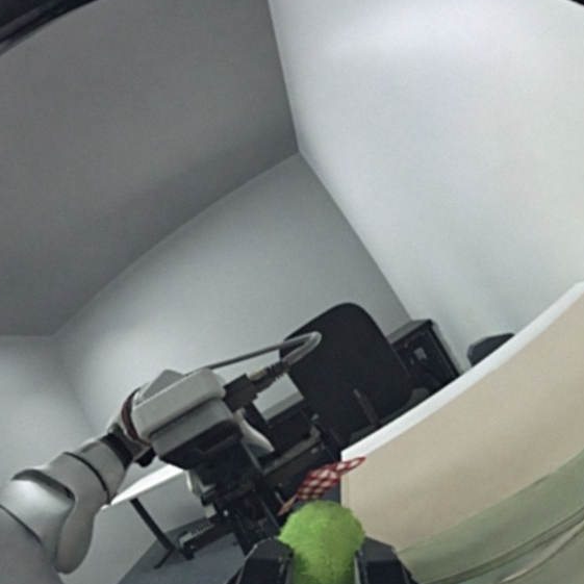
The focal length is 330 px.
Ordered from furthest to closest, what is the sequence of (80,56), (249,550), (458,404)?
(80,56)
(458,404)
(249,550)

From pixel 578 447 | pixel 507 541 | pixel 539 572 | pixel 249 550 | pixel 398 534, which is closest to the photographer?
pixel 539 572

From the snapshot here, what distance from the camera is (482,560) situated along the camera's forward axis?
0.279 feet

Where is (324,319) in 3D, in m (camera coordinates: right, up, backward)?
(0.134, -0.113, -1.362)

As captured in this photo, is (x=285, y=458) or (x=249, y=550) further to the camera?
(x=285, y=458)

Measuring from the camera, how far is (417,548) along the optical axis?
0.379 feet

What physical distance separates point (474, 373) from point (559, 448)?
0.414m

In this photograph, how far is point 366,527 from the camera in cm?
35.6

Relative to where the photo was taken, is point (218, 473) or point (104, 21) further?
point (104, 21)

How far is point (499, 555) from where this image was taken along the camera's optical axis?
82 millimetres

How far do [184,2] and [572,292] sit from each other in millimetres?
2046

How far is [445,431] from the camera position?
486 millimetres

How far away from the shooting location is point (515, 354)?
1.866ft

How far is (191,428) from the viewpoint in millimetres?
136

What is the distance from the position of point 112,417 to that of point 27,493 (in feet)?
0.541

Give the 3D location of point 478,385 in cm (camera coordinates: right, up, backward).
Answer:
(37.1, -18.8, -56.6)

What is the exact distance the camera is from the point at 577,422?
0.259m

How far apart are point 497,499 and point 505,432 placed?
0.134 m

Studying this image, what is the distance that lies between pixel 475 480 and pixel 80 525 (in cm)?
42.2

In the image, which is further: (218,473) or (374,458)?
(374,458)

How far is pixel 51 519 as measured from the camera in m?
0.160

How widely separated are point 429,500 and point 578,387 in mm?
259

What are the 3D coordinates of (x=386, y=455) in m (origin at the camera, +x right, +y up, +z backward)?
(0.171, -0.306, -0.543)
